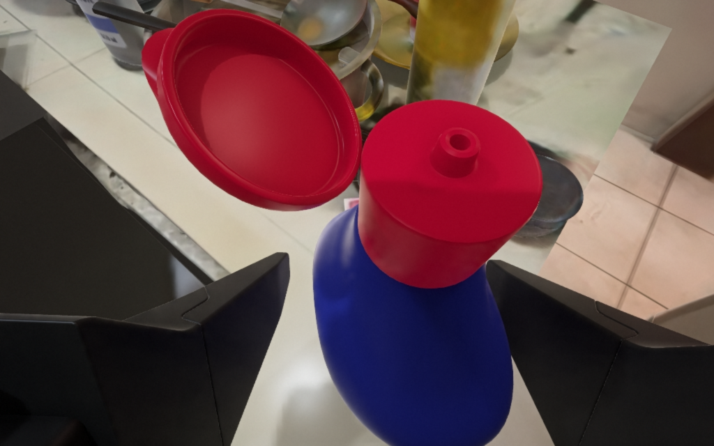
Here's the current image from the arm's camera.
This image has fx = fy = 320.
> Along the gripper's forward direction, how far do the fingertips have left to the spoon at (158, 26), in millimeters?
234 millimeters.
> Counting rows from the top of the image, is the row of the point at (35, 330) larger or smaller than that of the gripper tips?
Larger.
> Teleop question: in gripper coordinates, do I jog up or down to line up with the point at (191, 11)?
Up.
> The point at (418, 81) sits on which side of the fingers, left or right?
Right.
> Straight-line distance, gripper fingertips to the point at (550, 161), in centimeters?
29.1 centimeters.
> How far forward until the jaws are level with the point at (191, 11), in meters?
0.304 meters.
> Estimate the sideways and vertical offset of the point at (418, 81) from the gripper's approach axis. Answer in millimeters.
Right by 45 millimeters; up by 74 millimeters.
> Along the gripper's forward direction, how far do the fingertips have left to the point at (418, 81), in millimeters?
242 millimeters.
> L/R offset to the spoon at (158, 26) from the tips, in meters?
Left by 0.197 meters.
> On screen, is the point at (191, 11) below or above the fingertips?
Above.
